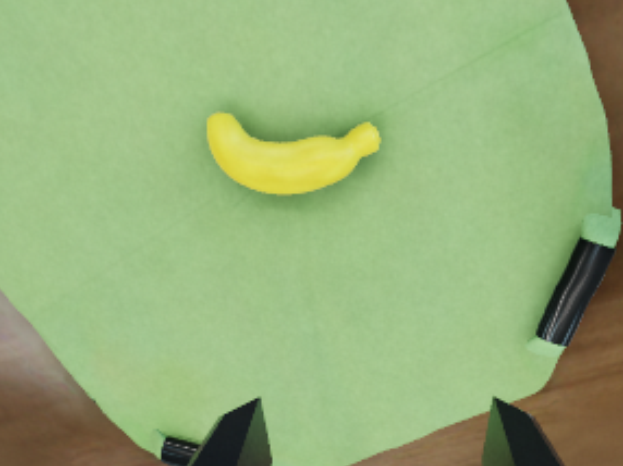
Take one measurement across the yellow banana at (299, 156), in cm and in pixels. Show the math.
Real span ≈ 6.1 cm
Edges: (211, 151), (359, 160)
Span in pixels = √((359 - 211)² + (160 - 151)²) = 148 px
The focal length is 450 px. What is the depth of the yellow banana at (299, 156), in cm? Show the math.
Distance = focal length · real span / span in pixels = 450 · 6.1 / 148 = 18.5 cm
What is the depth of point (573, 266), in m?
0.199
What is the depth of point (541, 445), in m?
0.096
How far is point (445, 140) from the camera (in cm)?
19.2
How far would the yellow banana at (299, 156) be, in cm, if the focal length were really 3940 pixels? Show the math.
Distance = focal length · real span / span in pixels = 3940 · 6.1 / 148 = 162.4 cm
